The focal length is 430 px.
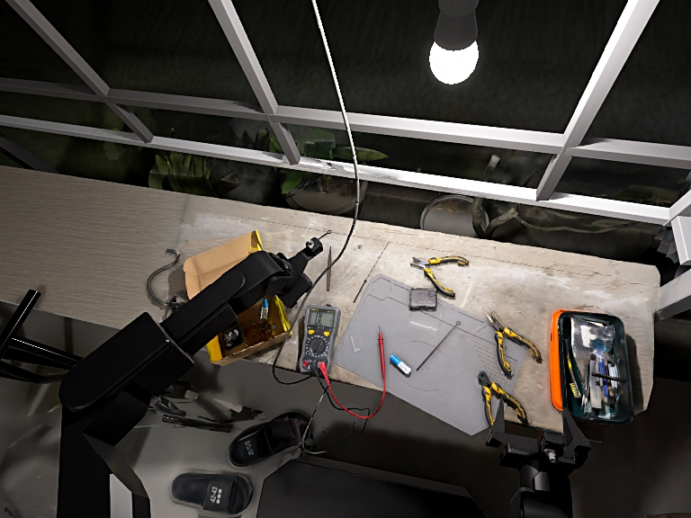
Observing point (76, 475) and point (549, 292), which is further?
point (549, 292)

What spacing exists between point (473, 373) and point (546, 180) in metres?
0.411

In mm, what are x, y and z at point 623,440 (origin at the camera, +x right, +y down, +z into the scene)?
(819, 535, 1283)

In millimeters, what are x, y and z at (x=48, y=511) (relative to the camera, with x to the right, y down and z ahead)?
(-1018, 864, 1480)

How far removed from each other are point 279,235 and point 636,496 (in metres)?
1.239

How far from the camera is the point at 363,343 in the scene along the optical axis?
0.958m

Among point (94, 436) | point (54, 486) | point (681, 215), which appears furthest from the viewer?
point (54, 486)

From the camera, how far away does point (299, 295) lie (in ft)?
2.783

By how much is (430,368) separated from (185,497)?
1012 millimetres

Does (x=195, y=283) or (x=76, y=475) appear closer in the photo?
(x=76, y=475)

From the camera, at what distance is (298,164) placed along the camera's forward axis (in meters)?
1.069

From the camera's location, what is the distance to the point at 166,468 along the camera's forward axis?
4.810 ft

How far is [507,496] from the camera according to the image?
1.279 m

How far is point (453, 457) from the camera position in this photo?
1.339 meters

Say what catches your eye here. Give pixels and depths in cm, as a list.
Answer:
- grey multimeter [323, 317]: 94.8 cm
- small yellow black pliers [440, 260]: 98.0 cm
- grey work mat [444, 384]: 90.0 cm
- black sandal [226, 496]: 135.4 cm
- yellow black diagonal cutters [501, 393]: 85.9 cm

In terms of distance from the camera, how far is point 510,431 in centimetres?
133.9

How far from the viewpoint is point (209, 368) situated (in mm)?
1568

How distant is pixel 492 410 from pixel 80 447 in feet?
2.347
